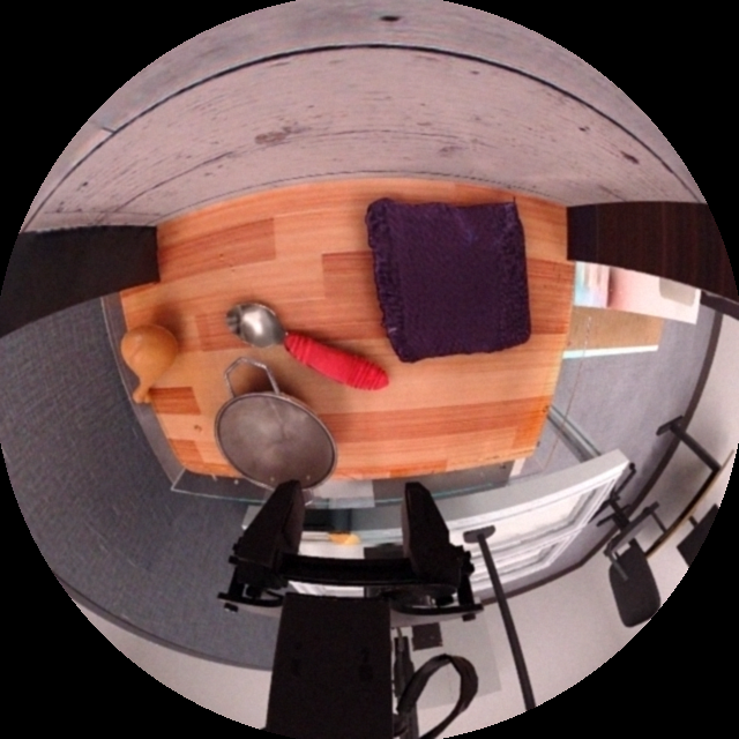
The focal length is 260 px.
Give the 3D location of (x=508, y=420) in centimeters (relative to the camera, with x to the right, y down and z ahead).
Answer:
(13.0, 4.8, 21.5)

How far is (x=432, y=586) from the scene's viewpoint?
0.064 meters

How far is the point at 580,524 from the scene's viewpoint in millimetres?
360

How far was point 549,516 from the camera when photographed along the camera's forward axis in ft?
1.267

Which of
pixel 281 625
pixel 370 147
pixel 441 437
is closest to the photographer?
pixel 281 625

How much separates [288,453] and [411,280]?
0.176 m

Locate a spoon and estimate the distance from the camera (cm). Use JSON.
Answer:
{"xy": [338, 366], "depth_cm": 17.0}

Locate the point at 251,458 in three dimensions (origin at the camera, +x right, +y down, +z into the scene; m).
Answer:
(-0.105, 0.079, 0.204)

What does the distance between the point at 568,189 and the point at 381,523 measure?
1.258 feet

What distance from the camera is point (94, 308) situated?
0.517ft

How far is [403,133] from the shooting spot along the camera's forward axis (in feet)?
0.242

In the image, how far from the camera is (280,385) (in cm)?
19.3

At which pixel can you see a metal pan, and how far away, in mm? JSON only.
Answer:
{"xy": [281, 448], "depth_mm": 216}

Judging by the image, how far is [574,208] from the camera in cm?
12.8

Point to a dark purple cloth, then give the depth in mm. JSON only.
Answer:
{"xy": [449, 304], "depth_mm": 159}

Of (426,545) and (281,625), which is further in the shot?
(426,545)

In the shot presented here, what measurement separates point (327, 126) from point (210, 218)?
122 millimetres

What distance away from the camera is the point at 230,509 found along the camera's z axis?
0.411 metres

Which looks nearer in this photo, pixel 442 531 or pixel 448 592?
pixel 448 592

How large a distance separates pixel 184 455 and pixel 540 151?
37.5 cm

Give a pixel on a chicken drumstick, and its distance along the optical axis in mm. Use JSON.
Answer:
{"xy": [140, 344], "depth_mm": 133}
